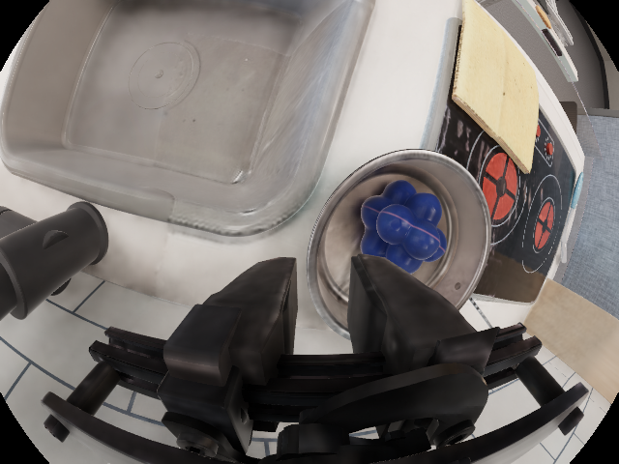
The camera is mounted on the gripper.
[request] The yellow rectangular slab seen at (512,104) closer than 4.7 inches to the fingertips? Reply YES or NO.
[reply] NO
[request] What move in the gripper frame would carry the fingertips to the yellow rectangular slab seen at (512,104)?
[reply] It's 14.3 centimeters right, 9.7 centimeters up and 6.0 centimeters forward.
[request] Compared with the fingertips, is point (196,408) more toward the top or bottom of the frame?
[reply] Point (196,408) is closer to the bottom edge than the fingertips.
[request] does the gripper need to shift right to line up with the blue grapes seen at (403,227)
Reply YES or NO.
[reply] YES
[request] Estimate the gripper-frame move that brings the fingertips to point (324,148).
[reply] In the end effector's own frame, reaching point (324,148) takes a move of 0.4 centimeters right, 4.7 centimeters up and 4.0 centimeters forward.
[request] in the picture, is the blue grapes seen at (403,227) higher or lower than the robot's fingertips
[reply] The blue grapes seen at (403,227) is higher in the picture.
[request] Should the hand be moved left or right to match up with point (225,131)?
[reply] Pretty sure it's left.
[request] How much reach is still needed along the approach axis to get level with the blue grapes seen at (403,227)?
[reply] 1.9 centimeters more.
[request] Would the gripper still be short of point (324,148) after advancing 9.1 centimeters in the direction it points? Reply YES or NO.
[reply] NO
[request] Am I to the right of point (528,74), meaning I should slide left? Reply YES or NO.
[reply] NO
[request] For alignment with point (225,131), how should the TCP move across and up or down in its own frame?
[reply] The sideways and vertical offset from the gripper's axis to point (225,131) is 6.3 centimeters left and 6.6 centimeters up.
